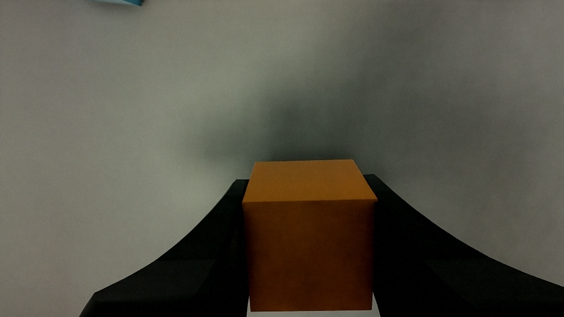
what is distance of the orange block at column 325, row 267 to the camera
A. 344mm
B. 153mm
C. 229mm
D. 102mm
D
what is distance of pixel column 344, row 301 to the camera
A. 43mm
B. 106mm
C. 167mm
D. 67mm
B
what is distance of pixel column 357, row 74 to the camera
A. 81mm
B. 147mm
B
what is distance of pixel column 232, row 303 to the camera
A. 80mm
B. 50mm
A
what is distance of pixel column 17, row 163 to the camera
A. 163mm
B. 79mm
A
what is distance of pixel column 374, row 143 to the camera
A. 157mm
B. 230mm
A
